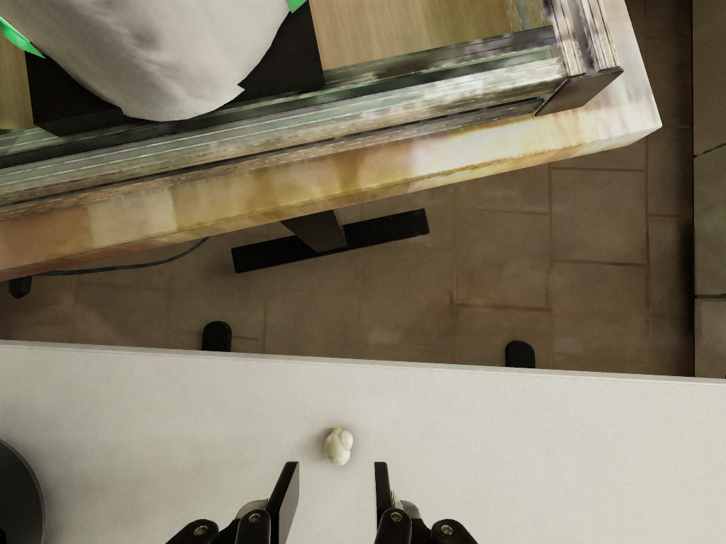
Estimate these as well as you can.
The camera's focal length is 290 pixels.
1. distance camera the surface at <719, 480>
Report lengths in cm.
20.0
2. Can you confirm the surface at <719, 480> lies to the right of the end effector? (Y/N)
Y
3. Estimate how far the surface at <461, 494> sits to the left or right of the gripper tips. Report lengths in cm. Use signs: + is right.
8.3
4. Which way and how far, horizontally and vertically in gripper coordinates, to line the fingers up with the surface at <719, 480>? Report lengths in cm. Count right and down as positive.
26.1, 2.8
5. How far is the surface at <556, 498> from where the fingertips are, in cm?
15.9
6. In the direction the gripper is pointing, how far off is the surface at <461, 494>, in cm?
4.3
